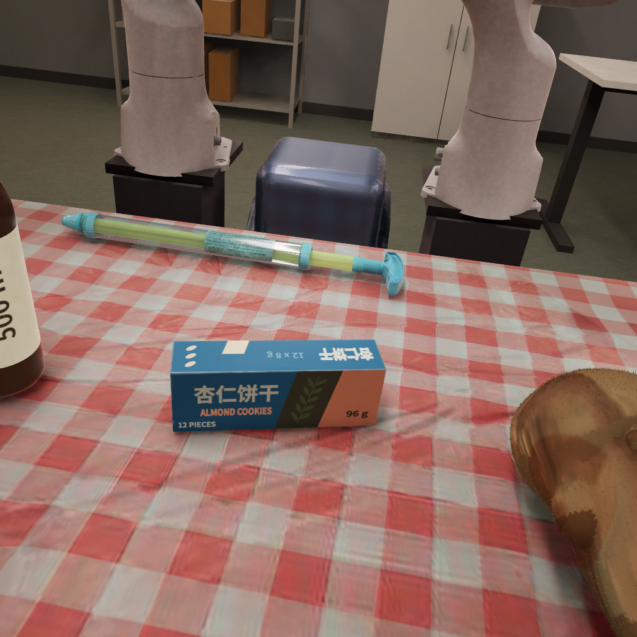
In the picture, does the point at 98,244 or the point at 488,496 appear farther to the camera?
the point at 98,244

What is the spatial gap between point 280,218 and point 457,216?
280 mm

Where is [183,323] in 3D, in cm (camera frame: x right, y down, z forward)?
(-13.3, 0.5, 57.4)

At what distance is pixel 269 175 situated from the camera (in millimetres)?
911

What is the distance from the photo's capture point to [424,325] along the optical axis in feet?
2.003

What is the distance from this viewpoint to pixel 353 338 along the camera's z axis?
57.8cm

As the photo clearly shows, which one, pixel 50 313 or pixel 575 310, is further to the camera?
pixel 575 310

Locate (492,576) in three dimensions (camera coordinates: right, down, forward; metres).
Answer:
(0.110, 0.163, 0.367)

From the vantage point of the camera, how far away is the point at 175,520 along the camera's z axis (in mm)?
380

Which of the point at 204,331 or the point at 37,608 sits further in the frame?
the point at 204,331

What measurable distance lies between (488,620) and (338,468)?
0.140m

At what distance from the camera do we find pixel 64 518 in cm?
37.4

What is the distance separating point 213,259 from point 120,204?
313 millimetres

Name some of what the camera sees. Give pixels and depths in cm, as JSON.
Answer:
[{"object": "blue box", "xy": [355, 367], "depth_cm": 43.8}, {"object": "water blaster", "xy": [91, 221], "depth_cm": 68.4}]

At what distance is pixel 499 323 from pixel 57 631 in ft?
1.601

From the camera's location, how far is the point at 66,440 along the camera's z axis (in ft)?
1.413

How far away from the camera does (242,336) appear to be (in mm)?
564

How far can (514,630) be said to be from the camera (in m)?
0.339
